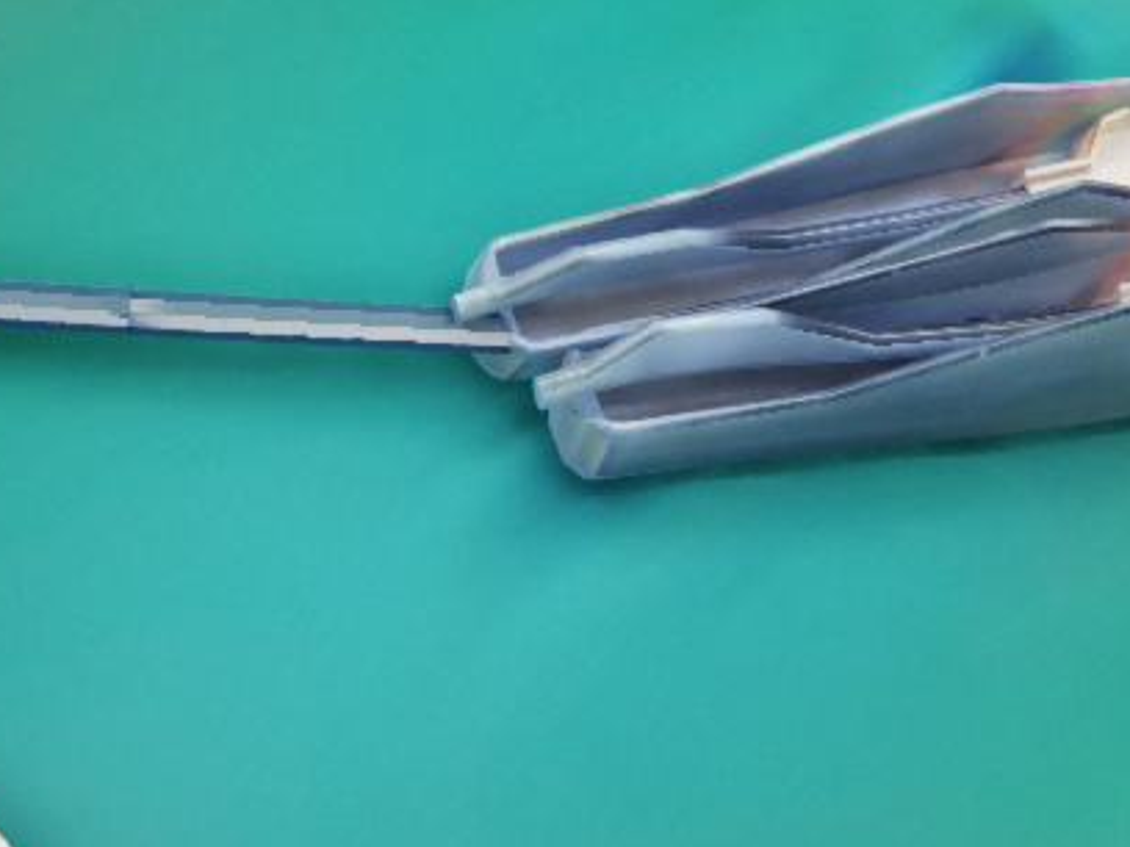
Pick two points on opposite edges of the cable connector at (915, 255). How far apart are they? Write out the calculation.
Physical size ≈ 4.6 cm
Opposite edges: (894, 116), (944, 439)
Size in pixels = √((944 − 894)² + (439 − 116)²) = 327 px
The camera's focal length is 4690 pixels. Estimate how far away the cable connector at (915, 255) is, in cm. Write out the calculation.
Distance = focal length × physical size ÷ size in pixels = 4690 × 4.6 ÷ 327 = 66.0 cm
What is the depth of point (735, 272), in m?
0.67
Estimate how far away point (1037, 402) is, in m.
0.66
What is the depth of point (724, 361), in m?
0.64
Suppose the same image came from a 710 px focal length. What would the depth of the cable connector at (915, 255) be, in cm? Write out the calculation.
Distance = focal length × physical size ÷ size in pixels = 710 × 4.6 ÷ 327 = 10.0 cm
